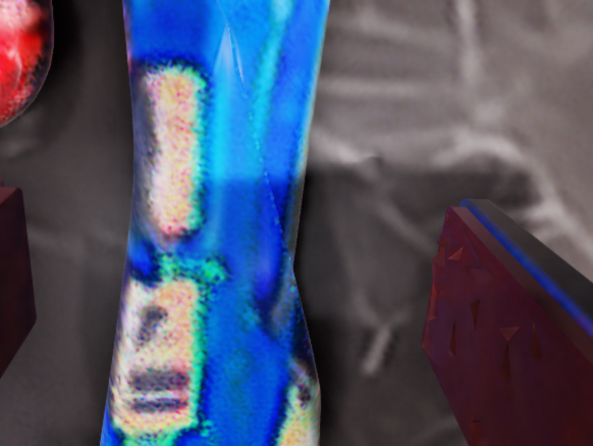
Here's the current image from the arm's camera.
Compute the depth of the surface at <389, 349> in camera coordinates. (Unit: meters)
0.122 m.
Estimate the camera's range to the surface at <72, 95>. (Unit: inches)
4.2 in.
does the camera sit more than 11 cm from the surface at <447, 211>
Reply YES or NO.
NO.
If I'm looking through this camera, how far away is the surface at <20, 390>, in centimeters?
10.9 cm.
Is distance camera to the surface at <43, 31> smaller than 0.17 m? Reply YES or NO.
YES.
